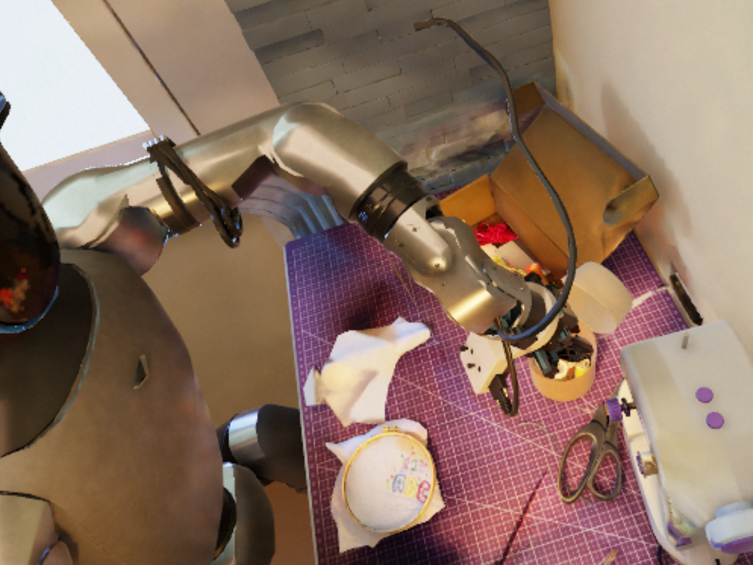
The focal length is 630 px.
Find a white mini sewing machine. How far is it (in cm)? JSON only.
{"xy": [706, 391], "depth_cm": 45.8}
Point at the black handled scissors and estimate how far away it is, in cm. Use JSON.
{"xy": [599, 427], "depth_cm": 64.0}
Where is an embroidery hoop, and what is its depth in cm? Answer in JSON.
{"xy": [397, 497], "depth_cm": 63.6}
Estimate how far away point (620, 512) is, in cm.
60.2
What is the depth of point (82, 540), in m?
0.39
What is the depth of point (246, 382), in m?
1.40
